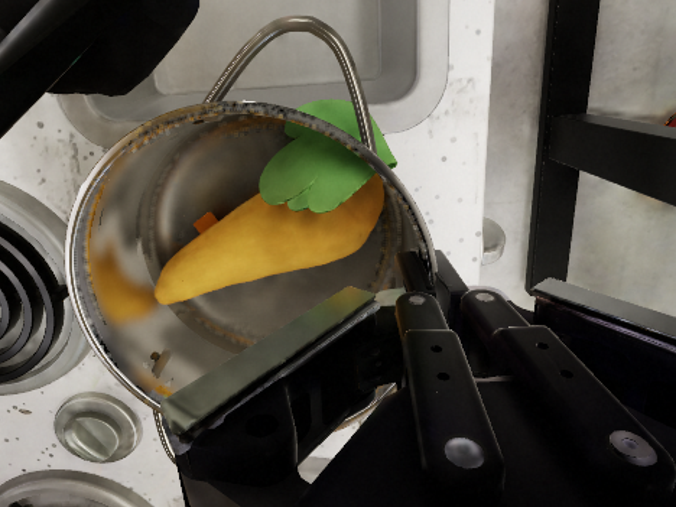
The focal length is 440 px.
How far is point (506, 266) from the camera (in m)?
0.866
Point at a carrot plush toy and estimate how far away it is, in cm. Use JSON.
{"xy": [334, 188], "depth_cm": 14.5}
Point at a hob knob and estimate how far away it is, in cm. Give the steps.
Position in the image: (90, 426)
Endpoints: (66, 422), (116, 448)
Apparent span = sqrt((116 - 66)^2 + (448 - 422)^2) = 56 px
Physical span ≈ 3.4 cm
Depth = focal length * physical span / apparent span = 440 * 3.4 / 56 = 26.7 cm
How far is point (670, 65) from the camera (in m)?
0.743
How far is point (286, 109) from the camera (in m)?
0.132
